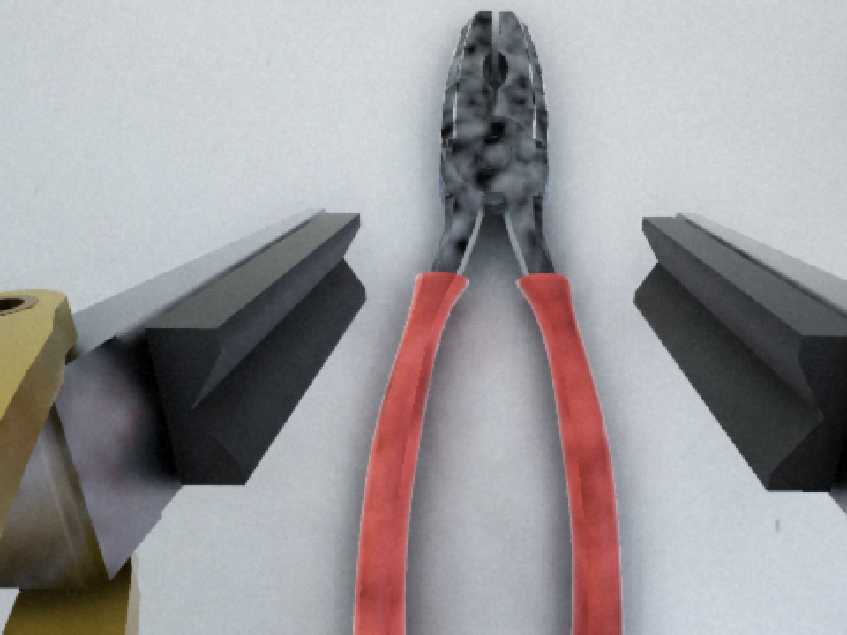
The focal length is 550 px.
Homework: in the wrist camera image, how far above or below the gripper axis is the red handled pliers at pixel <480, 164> in cm? Answer: up: 1.8 centimetres
You're looking through the wrist camera. How would you move to aim straight at the spot at pixel <472, 50> in cm? Answer: left: 0.8 centimetres, up: 4.7 centimetres
What move in the plane normal to the approach direction makes the tool tip face the spot at pixel <494, 171> head-on in cm? Answer: left: 0.1 centimetres, up: 1.6 centimetres
Side offset from my fingertips to the red handled pliers in cm? Answer: left: 0.5 centimetres
Tell me whether the jaws would still fall short of the red handled pliers once pushed 1 centimetre along their axis. Answer: yes
what's the side-to-side gap from the fingers to the spot at pixel <468, 48>
In cm, please. Answer: left: 0.9 centimetres
